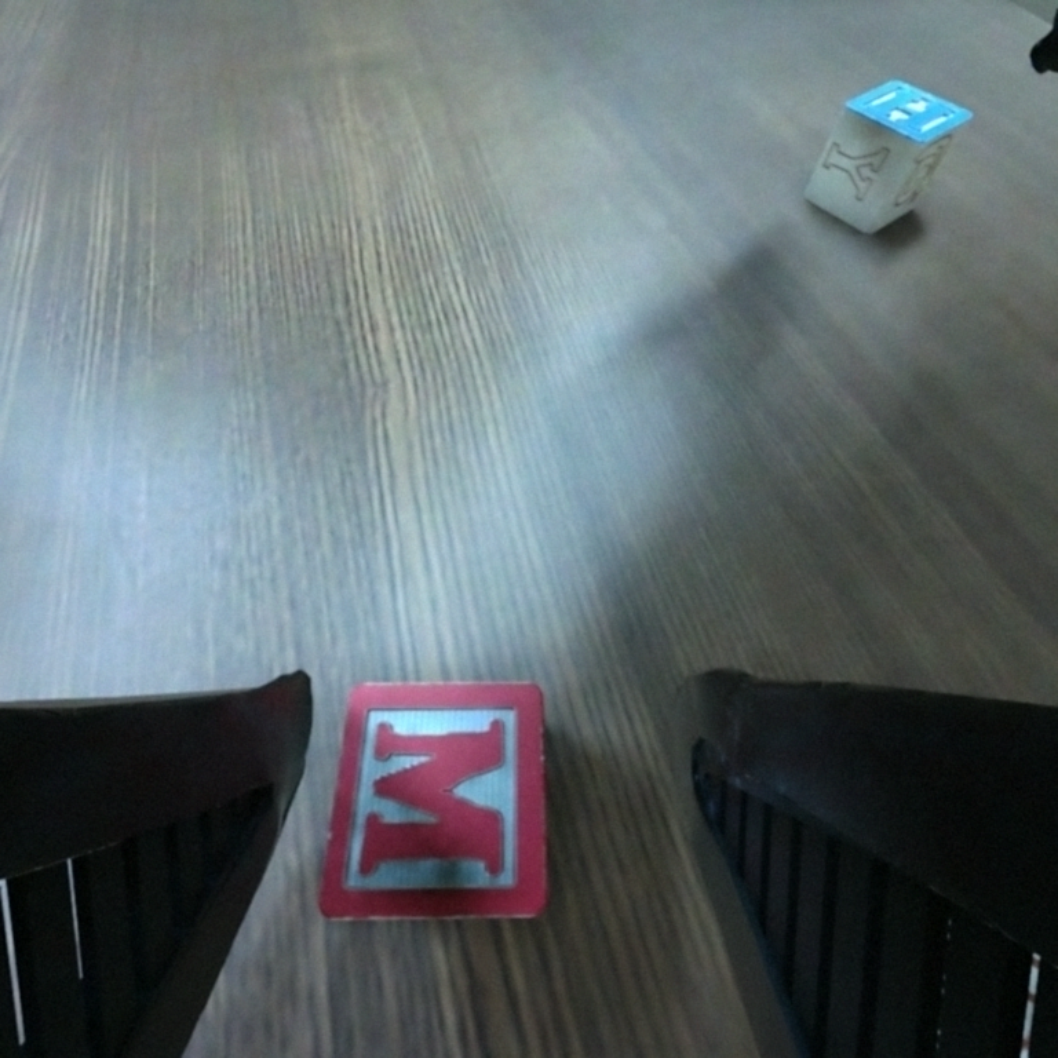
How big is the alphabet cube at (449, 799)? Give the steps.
Physical span ≈ 3.0 cm
Opposite edges: (333, 801), (545, 798)
Apparent span = √((545 − 333)² + (801 − 798)²) = 212 px
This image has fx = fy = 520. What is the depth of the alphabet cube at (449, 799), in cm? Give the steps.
Distance from the camera = focal length × physical span ÷ apparent span = 520 × 3.0 ÷ 212 = 7.4 cm
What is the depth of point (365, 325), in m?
0.163
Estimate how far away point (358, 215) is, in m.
0.190
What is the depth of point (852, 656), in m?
0.115
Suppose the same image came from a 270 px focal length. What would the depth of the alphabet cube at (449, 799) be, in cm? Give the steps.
Distance from the camera = focal length × physical span ÷ apparent span = 270 × 3.0 ÷ 212 = 3.8 cm
